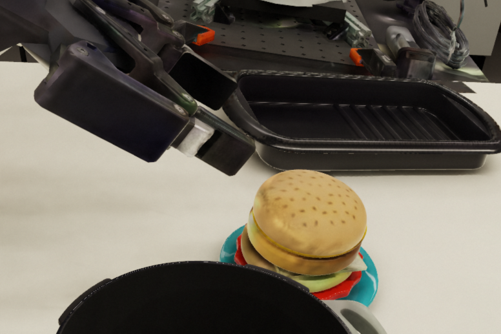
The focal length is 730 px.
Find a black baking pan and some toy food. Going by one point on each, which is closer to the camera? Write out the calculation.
Black baking pan: pixel (390, 108), depth ≈ 73.0 cm
Toy food: pixel (305, 201), depth ≈ 40.5 cm
Depths: 40.5 < 73.0
Closer to the camera: toy food
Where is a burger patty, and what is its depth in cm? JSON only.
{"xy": [267, 250], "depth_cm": 40.6}
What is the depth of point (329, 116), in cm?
68.2
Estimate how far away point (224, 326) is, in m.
0.33
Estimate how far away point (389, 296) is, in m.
0.46
